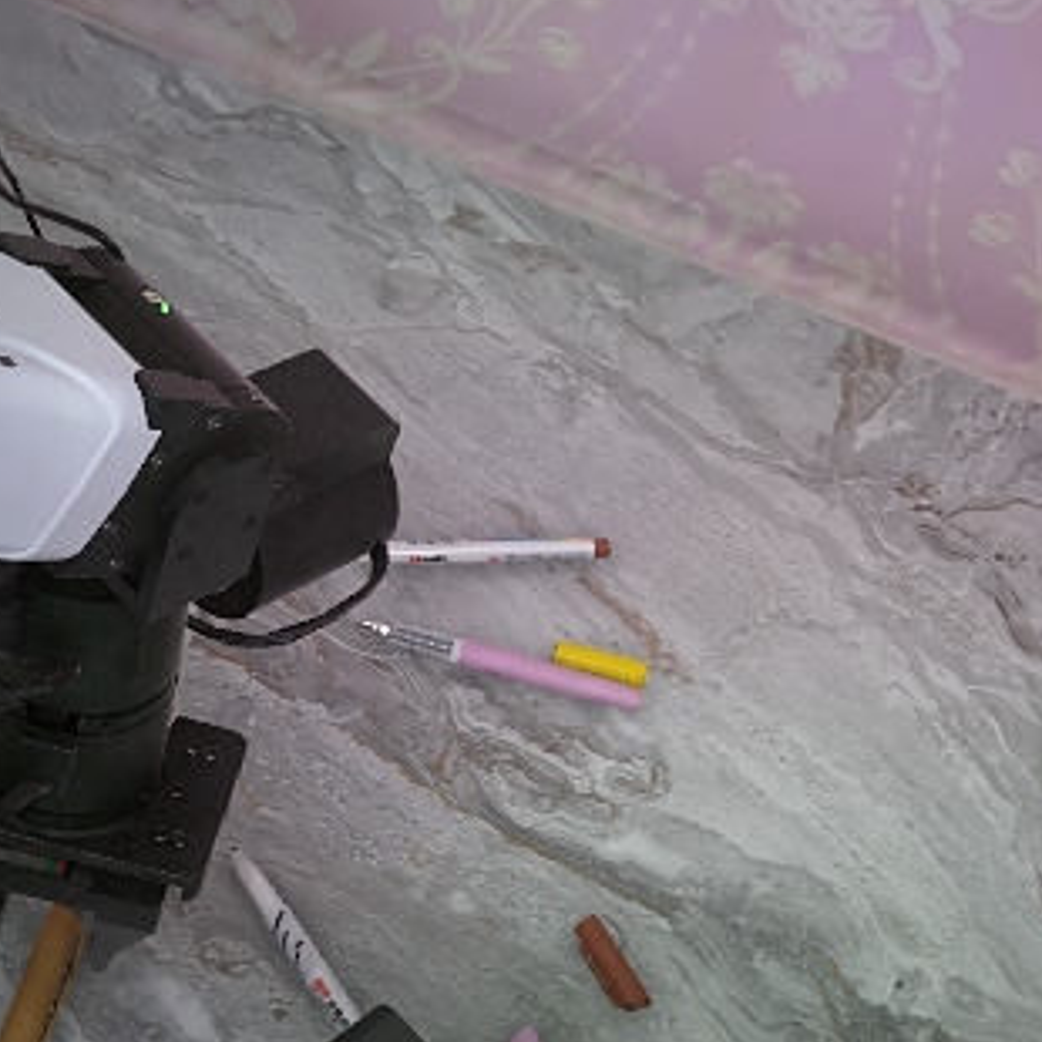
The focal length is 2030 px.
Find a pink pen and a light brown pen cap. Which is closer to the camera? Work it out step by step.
Pink pen: pixel (613, 694), depth: about 86.7 cm
Light brown pen cap: pixel (48, 966), depth: about 72.9 cm
Compare the depths: 72.9 < 86.7
Closer to the camera: light brown pen cap
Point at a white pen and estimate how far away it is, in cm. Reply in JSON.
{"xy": [428, 552], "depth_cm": 87.9}
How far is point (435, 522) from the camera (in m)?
0.901
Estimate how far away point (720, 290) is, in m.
1.029
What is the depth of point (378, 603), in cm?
86.9
